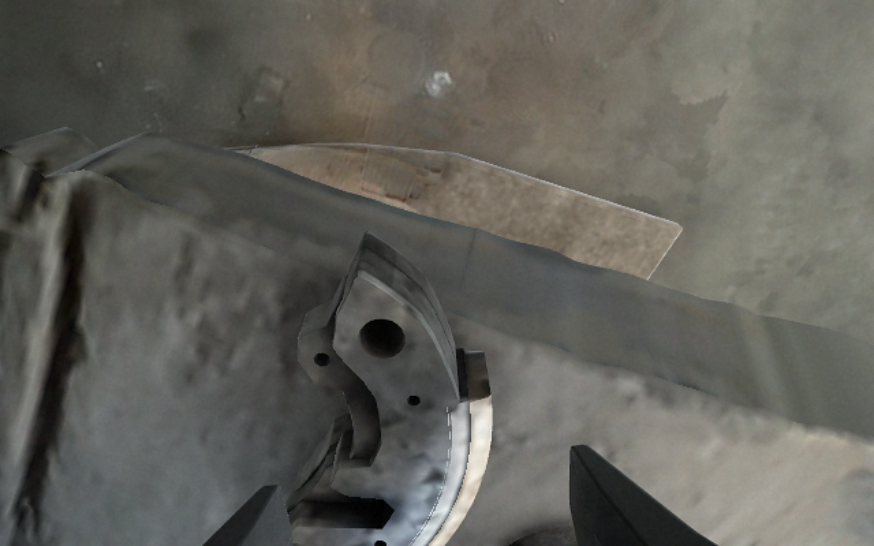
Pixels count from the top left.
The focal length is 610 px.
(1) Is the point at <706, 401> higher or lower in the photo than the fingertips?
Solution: Higher.
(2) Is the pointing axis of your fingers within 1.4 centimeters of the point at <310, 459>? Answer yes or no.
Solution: No.
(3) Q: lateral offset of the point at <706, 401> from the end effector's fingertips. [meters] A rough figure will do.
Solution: 0.07 to the right
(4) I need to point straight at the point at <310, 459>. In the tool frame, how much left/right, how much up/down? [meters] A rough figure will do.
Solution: 0.03 to the left, 0.02 down
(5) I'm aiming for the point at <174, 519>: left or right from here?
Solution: left
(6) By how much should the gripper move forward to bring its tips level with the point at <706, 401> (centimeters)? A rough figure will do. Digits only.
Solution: 3
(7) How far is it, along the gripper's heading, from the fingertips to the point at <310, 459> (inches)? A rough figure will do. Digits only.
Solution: 1
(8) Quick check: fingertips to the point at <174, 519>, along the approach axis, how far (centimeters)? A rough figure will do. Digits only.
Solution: 4
